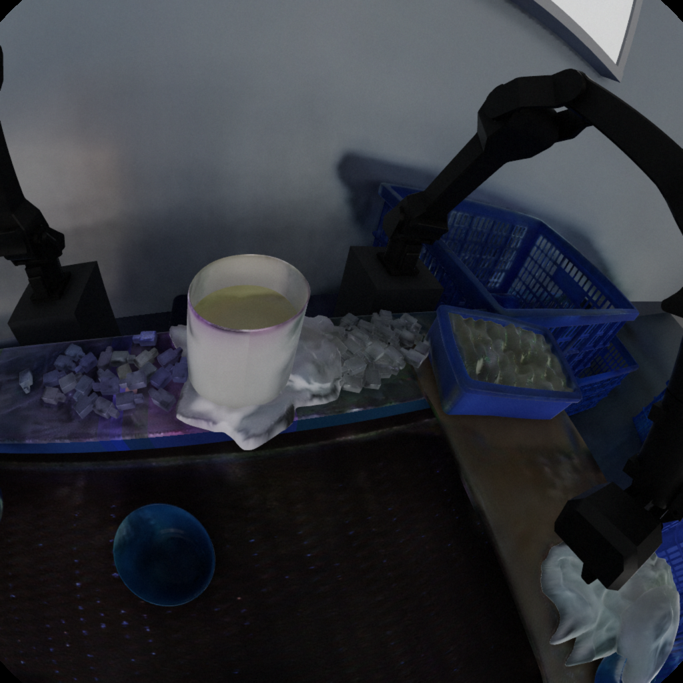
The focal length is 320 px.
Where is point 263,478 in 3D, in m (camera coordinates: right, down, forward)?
(-0.080, 0.140, 0.303)

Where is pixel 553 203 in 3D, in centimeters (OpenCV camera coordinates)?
(98.9, -64.3, 118.4)

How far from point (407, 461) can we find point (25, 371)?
1.607 feet

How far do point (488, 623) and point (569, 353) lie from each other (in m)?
0.826

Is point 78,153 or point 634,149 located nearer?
point 634,149

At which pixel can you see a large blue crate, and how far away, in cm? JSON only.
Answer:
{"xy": [504, 281], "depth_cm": 138.3}

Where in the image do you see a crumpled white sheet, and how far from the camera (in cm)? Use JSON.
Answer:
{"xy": [312, 353], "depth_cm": 36.1}

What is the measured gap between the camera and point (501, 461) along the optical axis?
324 millimetres

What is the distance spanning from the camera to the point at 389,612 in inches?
8.99

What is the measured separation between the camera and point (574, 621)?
17.2 centimetres

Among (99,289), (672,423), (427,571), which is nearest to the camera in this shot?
(672,423)

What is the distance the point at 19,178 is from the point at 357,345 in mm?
996

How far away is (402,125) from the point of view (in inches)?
31.41

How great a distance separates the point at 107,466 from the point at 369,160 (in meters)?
0.965

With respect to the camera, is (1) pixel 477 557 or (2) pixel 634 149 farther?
(1) pixel 477 557

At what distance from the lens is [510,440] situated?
1.140ft

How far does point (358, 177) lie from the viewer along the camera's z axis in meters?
0.897

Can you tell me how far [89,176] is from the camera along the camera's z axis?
0.583 metres

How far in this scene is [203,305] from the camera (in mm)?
315
